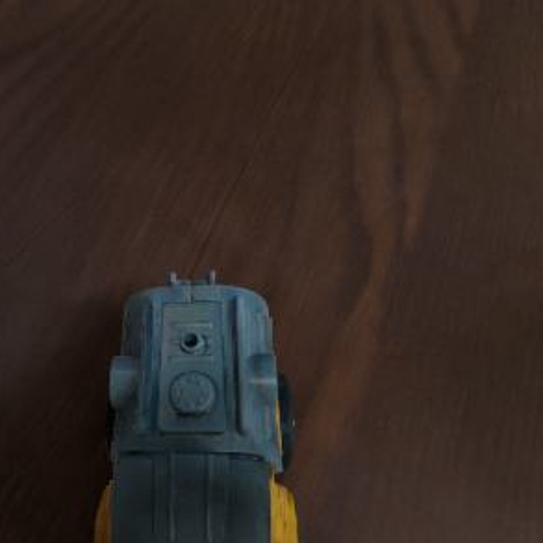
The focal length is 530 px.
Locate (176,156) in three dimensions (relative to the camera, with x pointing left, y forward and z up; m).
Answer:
(0.051, 0.268, 0.061)

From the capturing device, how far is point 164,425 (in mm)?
133

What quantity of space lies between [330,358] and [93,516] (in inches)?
4.25

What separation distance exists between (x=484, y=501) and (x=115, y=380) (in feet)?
0.446

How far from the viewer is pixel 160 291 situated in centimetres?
15.5

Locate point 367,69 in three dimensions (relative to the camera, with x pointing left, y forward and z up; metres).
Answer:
(-0.050, 0.310, 0.115)

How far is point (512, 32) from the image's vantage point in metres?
0.332

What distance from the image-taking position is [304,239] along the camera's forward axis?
0.249 meters

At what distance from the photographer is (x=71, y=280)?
0.227 meters

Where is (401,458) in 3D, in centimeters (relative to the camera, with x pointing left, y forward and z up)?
(-4.3, 20.5, -6.7)

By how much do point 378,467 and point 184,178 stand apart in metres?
0.154

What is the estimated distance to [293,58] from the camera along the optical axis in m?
0.312

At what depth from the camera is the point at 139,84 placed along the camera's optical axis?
29.4 cm

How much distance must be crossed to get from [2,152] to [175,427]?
205 millimetres

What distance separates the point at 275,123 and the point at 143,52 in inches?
3.90

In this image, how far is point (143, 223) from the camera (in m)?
0.246

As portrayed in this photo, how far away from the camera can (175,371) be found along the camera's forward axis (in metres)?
0.141
